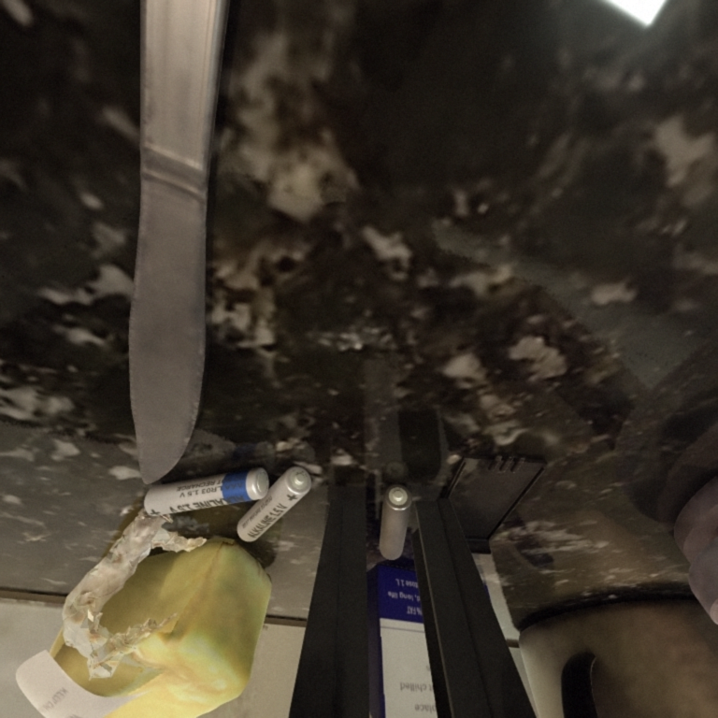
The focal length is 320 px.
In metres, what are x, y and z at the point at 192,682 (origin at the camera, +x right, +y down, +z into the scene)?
(-0.061, 0.119, 0.119)

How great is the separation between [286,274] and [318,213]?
0.015 m

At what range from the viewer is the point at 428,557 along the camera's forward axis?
0.097 meters

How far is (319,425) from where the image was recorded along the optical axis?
10.2 centimetres

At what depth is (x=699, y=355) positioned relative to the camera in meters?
0.084

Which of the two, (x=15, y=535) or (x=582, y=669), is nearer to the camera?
(x=15, y=535)

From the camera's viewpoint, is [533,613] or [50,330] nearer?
[50,330]

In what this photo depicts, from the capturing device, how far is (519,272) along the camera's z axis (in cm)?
7.1

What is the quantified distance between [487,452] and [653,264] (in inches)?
2.70

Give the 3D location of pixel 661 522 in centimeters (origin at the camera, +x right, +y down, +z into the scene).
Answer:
(13.1, 7.0, 14.0)

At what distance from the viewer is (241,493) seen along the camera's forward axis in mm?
107

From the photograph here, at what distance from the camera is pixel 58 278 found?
0.071 m

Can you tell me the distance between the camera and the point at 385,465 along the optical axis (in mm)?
114

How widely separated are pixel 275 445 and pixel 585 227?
10.1cm

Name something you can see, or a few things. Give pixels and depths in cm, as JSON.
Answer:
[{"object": "steel table knife", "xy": [173, 394], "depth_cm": 8.9}, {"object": "black battery cover", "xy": [486, 478], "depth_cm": 11.6}, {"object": "wrapped yellow block", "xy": [155, 644], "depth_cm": 11.3}, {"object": "silver battery", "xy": [394, 516], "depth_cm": 11.5}]

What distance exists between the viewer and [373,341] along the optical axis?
8.2 centimetres

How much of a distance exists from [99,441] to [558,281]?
141 mm

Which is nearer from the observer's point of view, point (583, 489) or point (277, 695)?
point (583, 489)
